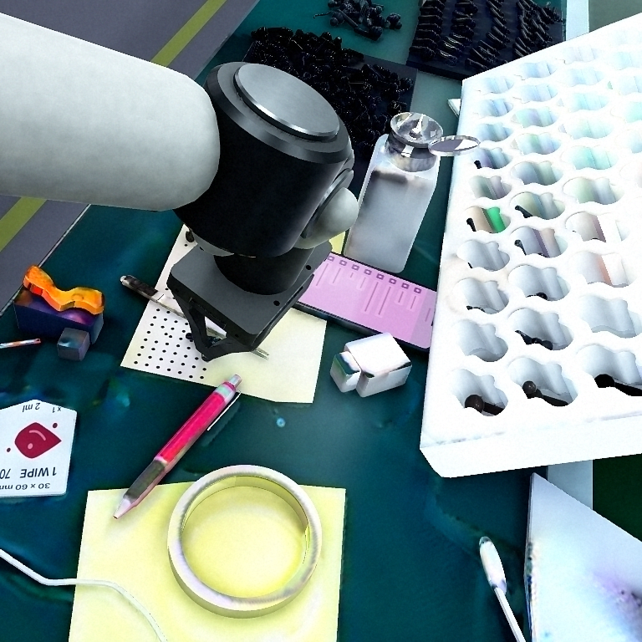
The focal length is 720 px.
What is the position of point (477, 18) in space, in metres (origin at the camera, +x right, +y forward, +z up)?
(0.223, 1.023, 0.429)

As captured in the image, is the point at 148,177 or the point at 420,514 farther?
the point at 420,514

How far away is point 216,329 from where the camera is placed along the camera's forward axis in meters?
0.56

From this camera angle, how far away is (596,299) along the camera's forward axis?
0.51m

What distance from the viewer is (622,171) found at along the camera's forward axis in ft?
1.95

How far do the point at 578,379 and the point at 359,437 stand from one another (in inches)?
6.22

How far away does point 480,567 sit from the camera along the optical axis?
0.47 metres

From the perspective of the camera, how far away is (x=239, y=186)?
0.28 metres

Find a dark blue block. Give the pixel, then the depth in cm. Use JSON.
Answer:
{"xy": [78, 330], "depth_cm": 52.7}

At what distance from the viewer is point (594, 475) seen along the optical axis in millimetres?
546

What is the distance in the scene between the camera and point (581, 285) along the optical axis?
1.718 feet

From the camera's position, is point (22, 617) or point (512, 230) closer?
point (22, 617)

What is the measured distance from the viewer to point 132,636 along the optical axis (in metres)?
0.41

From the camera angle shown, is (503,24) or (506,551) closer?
(506,551)

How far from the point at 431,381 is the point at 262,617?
7.92 inches

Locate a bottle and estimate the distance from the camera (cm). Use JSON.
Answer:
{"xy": [403, 187], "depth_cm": 58.1}

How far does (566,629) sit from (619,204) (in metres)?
0.32

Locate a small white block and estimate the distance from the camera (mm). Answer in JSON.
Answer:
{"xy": [378, 356], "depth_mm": 546}

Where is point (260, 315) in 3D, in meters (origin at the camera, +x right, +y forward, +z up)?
(-0.036, 0.431, 0.003)

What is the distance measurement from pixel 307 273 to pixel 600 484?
0.913ft
